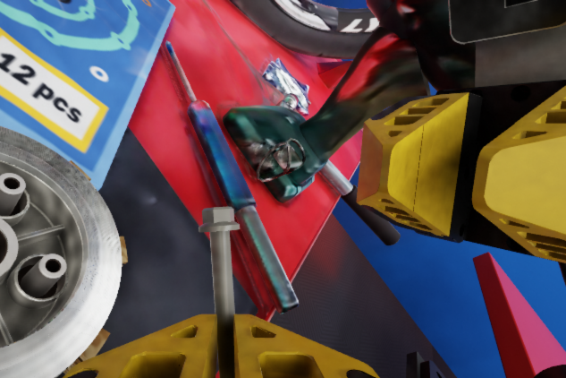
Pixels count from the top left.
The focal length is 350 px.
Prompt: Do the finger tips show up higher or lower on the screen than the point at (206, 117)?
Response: The finger tips are lower in the picture.

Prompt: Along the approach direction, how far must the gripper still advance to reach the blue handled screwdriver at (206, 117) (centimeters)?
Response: 23.1 centimeters in the pointing direction.

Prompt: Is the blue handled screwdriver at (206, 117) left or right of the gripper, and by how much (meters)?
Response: Roughly 0.022 meters left for the blue handled screwdriver at (206, 117).

